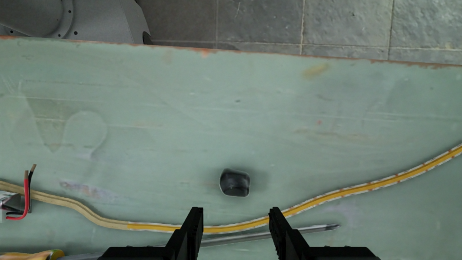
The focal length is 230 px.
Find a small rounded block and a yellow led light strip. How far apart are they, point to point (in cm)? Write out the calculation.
Small rounded block: at (240, 188), depth ≈ 19.8 cm
Yellow led light strip: at (415, 171), depth ≈ 20.7 cm
Difference in the image plane ≈ 15.6 cm
Depth difference = 20.7 − 19.8 = 0.9 cm
Distance = √(difference in the image plane² + depth difference²) = √(15.6² + 0.9²) = 15.6 cm
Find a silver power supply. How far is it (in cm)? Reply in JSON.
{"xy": [12, 204], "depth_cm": 20.6}
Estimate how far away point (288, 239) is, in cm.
11.1
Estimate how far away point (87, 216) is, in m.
0.213
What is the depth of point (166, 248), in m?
0.089
